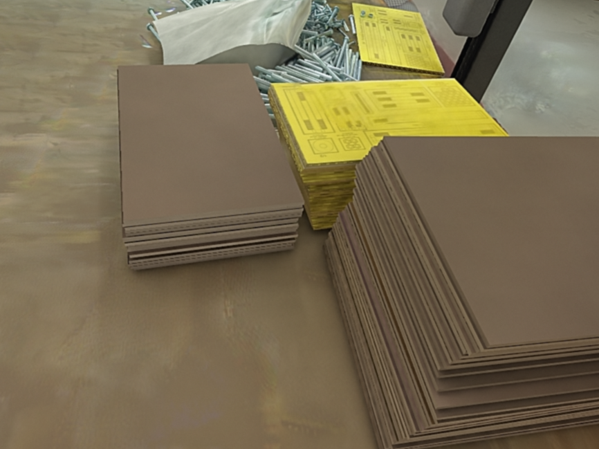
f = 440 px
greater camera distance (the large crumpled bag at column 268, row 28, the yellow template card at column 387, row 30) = the yellow template card
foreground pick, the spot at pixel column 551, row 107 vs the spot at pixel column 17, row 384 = the spot at pixel column 17, row 384
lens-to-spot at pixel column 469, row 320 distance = 16.8 inches
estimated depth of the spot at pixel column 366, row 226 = 23.1 inches
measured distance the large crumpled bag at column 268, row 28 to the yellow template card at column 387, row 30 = 20.3 inches
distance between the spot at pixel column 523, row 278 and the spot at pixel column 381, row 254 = 6.1 inches
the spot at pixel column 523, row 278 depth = 18.2 inches
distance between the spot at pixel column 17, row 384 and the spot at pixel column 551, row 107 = 115.6 inches
